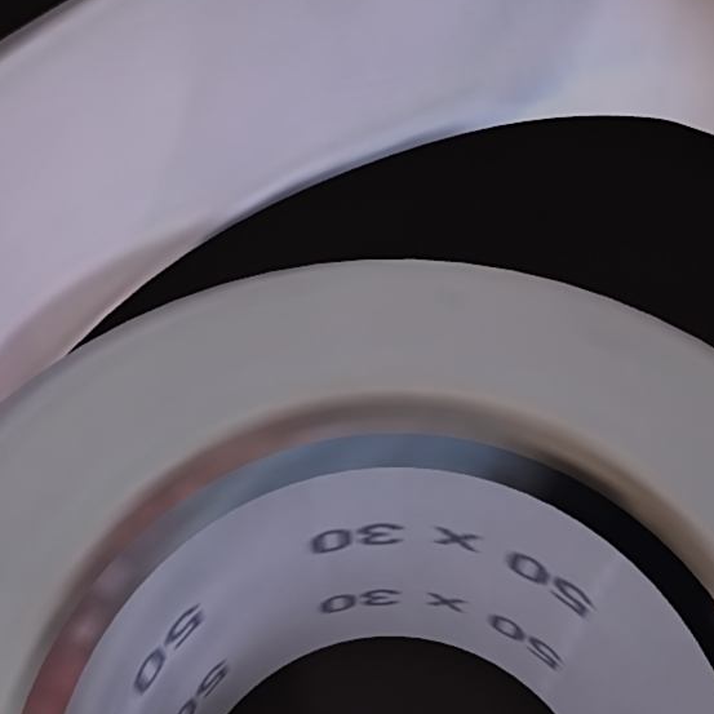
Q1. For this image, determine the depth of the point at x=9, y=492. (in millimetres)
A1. 86 mm

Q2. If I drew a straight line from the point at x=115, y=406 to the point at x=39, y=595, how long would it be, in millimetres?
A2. 16 mm

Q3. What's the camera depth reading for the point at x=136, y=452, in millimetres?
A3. 87 mm

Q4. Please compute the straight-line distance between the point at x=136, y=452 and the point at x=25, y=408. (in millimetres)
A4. 10 mm

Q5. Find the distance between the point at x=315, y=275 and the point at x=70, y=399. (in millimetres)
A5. 23 mm

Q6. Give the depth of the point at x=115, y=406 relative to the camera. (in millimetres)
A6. 90 mm

